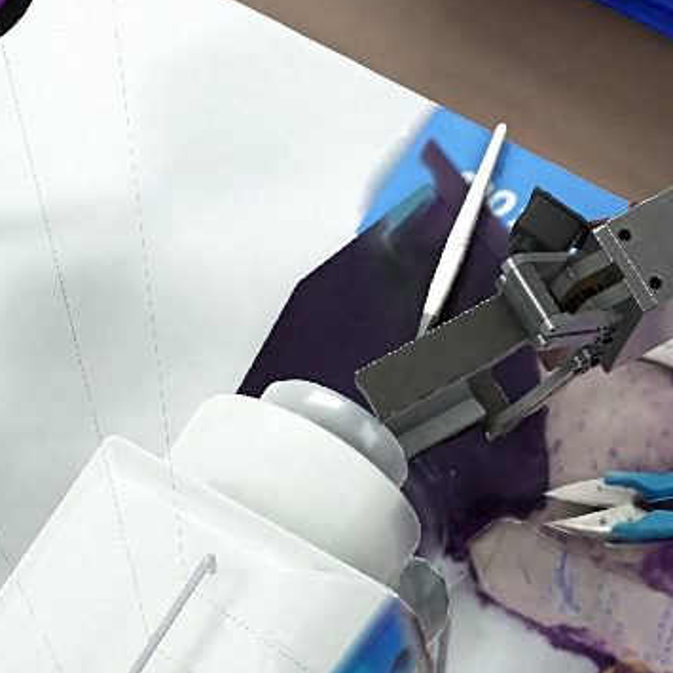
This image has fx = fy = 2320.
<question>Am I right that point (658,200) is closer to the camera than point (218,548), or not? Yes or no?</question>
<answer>no</answer>
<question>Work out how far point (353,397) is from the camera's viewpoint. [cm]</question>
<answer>Close to 104 cm.</answer>
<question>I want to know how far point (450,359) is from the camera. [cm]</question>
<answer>Close to 88 cm.</answer>
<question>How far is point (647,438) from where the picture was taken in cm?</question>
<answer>Approximately 104 cm.</answer>
